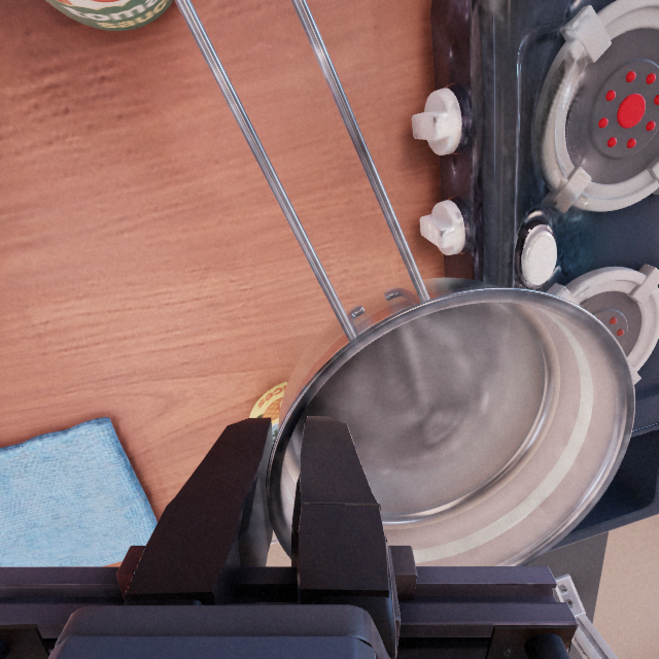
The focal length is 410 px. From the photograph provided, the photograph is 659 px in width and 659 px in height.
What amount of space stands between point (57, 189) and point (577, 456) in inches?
8.92

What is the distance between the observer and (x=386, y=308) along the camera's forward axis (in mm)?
96

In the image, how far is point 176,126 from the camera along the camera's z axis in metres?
0.18

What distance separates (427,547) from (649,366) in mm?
199

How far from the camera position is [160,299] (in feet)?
0.69

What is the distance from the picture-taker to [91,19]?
148 millimetres

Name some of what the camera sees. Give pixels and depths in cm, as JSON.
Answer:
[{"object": "silver metal pan", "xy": [480, 391], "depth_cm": 12.8}]

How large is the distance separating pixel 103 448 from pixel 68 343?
0.06 meters

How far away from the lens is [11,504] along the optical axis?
9.00 inches

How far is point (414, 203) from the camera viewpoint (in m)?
0.22

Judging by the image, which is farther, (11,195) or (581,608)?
(581,608)

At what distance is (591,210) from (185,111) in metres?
0.19

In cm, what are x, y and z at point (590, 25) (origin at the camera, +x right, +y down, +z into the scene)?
(9.8, -11.4, 15.4)

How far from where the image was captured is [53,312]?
201 millimetres

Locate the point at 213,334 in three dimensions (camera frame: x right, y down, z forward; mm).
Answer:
(-63, 3, 222)

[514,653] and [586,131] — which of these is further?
[586,131]

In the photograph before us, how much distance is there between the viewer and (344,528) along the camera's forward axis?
0.233 feet

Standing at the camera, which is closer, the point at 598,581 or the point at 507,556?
the point at 507,556
